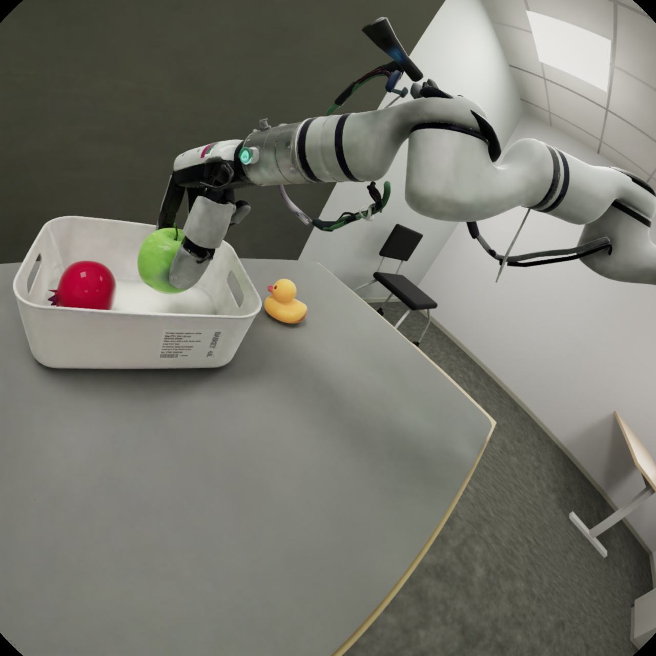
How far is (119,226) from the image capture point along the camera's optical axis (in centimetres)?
34.2

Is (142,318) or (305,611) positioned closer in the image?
(305,611)

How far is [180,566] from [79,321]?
220 millimetres

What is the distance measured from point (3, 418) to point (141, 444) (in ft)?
0.483

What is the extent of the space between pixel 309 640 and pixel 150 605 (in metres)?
0.127

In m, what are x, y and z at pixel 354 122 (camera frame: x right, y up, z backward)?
(0.019, 0.144, -0.183)

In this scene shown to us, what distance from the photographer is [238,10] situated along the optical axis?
36.2 centimetres

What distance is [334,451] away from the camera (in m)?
0.345

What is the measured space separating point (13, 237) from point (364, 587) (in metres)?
0.805

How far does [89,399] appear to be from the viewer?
236 mm

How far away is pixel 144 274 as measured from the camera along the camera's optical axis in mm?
293

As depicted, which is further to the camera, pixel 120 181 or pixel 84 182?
pixel 120 181

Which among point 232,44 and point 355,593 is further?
point 232,44

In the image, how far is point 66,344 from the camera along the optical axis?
8.61 inches

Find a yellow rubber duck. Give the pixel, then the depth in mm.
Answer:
[292,308], 504 mm

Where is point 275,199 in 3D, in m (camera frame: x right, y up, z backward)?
(-0.148, 0.362, -0.812)

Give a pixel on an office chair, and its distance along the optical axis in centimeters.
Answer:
(400, 231), 208.9 centimeters

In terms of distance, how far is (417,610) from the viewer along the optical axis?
0.805 metres

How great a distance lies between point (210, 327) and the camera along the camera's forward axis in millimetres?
297
